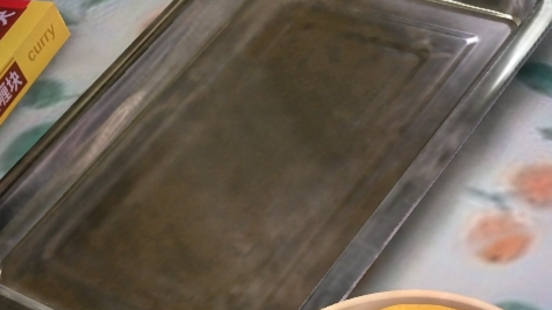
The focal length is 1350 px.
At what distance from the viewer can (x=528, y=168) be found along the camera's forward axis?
0.52 meters

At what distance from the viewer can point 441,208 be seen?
1.690 feet

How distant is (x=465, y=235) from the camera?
0.50 metres

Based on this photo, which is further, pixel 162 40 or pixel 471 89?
pixel 162 40

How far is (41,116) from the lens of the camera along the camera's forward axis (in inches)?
24.87

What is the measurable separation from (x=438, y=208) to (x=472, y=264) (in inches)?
1.27

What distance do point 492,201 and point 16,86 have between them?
0.816 ft

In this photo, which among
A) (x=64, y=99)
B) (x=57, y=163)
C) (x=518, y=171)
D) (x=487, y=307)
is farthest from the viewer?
(x=64, y=99)

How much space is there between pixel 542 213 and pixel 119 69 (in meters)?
0.21

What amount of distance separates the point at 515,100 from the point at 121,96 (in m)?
0.18

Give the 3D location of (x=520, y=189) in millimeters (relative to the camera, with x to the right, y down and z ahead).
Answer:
(92, 13, 510)

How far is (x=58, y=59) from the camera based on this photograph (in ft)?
2.16

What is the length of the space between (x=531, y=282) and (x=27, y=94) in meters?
0.28

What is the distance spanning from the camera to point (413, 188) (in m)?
0.50

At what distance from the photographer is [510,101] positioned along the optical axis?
21.44 inches

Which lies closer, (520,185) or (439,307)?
(439,307)

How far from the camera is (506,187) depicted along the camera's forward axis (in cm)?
51.2

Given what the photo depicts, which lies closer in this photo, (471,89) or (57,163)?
(471,89)

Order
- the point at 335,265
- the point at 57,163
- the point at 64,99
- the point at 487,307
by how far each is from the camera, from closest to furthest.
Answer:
the point at 487,307 < the point at 335,265 < the point at 57,163 < the point at 64,99

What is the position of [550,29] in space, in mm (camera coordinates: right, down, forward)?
(115, -53, 568)

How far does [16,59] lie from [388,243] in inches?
8.81

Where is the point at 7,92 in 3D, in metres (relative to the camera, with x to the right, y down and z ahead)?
(-0.127, -0.030, 0.637)

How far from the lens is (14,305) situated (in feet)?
1.71
